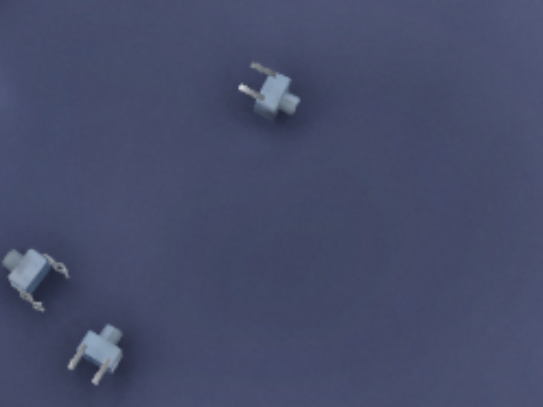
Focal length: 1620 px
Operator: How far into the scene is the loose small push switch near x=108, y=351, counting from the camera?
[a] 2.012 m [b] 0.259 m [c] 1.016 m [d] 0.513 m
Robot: [b] 0.259 m
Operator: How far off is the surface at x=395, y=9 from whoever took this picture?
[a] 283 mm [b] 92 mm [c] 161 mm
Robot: [a] 283 mm
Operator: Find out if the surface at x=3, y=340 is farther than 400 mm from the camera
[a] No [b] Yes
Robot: [a] No
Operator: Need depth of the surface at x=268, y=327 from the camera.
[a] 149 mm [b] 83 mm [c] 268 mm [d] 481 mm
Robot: [c] 268 mm
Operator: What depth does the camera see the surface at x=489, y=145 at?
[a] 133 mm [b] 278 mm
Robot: [b] 278 mm
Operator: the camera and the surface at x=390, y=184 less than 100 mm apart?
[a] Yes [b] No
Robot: [b] No
